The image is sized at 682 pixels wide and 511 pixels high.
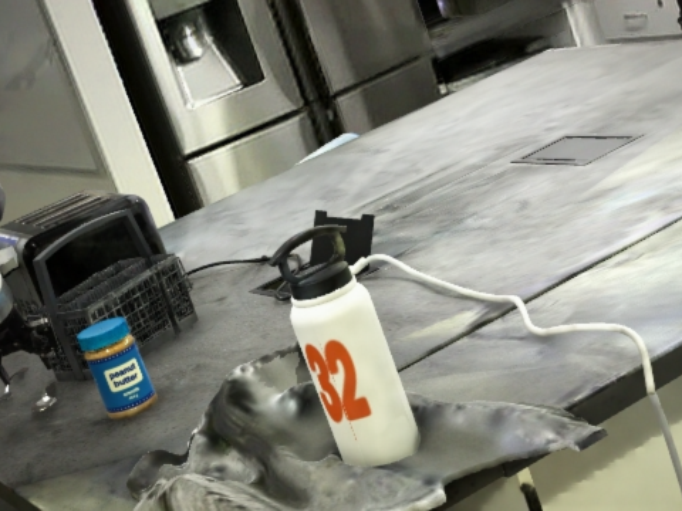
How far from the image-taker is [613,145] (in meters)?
2.868

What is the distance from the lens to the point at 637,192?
2.547 meters

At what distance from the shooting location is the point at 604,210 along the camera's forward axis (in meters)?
2.513

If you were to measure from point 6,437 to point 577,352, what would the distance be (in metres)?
0.920

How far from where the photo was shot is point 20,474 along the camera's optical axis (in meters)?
2.271

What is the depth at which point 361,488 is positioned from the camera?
69.63 inches

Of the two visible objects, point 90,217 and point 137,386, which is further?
point 90,217

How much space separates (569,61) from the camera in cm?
373.3

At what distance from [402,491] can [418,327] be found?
1.860 feet

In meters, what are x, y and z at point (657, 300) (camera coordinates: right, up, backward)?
(0.395, -0.056, -2.072)

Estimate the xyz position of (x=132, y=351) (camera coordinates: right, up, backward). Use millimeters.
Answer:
(-292, -135, -2334)

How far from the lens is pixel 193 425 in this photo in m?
2.219

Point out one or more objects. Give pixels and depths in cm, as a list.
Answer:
- dark grey cutlery basket (148,288): 262.8 cm
- white water bottle (348,369): 178.8 cm
- white power cable (479,295): 230.0 cm
- peanut butter jar (127,366): 232.4 cm

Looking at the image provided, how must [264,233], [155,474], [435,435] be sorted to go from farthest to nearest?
1. [264,233]
2. [155,474]
3. [435,435]

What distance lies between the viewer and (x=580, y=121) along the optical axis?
10.288ft

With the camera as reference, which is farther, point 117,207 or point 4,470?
point 117,207

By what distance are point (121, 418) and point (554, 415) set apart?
2.563 feet

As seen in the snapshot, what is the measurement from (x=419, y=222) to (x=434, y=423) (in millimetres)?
1035
